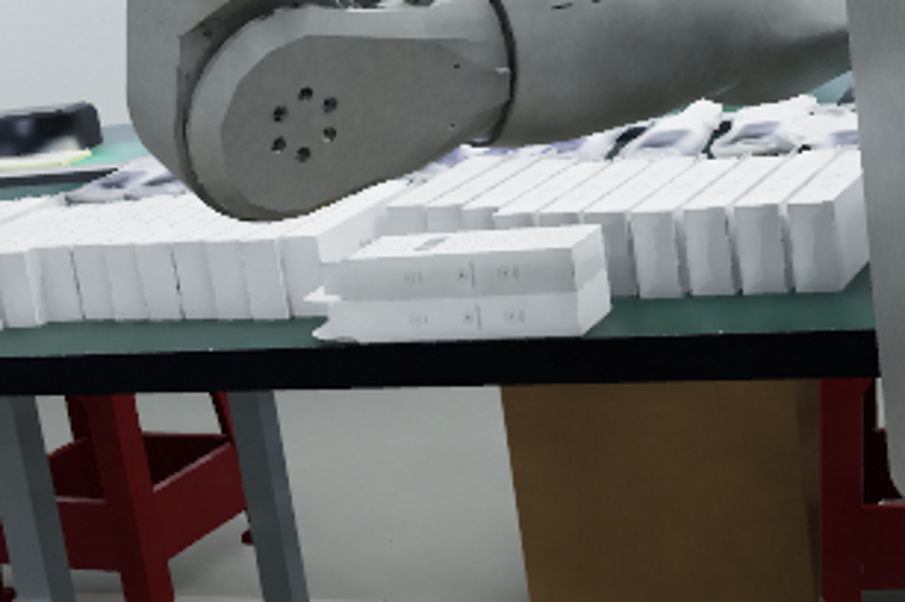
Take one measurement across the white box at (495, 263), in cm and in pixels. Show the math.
Actual size ≈ 19.0 cm
Edge pixels: (321, 273), (603, 257)
Size in the image = √((603 - 321)² + (273 - 257)²) = 282 px
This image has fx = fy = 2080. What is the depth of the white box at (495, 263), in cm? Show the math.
Depth = focal length · actual size / size in the image = 2080 · 19.0 / 282 = 140.1 cm
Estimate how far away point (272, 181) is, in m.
0.972
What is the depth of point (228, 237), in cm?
151.5
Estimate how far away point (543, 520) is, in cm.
280.7
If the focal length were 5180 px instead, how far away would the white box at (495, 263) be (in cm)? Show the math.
Depth = focal length · actual size / size in the image = 5180 · 19.0 / 282 = 349.0 cm
